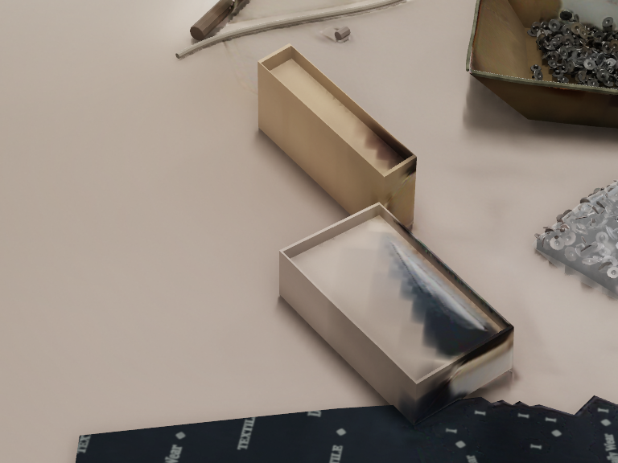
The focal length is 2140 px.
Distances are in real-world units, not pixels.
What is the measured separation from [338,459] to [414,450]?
0.142 feet

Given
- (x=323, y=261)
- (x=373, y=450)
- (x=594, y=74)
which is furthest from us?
(x=594, y=74)

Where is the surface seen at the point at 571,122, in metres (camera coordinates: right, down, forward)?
(0.177, -0.073, 1.438)

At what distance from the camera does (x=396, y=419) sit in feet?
4.01

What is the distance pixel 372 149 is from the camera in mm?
1347

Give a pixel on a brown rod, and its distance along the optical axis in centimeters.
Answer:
(215, 18), 151.0 centimeters

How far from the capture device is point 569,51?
58.29 inches

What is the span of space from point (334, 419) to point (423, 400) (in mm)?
53

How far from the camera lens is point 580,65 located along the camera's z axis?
4.842 feet

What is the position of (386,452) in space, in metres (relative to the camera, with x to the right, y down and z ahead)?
(0.044, 0.125, 1.204)

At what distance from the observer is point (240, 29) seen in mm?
1512

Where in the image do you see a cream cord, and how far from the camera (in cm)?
[363, 7], 153.4 cm

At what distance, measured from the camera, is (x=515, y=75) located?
4.777 feet

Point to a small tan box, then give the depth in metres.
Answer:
(368, 162), 1.321 metres

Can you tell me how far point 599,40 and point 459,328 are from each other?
1.100 ft

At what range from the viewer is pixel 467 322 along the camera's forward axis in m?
1.25

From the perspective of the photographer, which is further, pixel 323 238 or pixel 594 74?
pixel 594 74

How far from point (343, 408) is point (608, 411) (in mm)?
154

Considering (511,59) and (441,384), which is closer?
(441,384)

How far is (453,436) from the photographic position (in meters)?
1.21
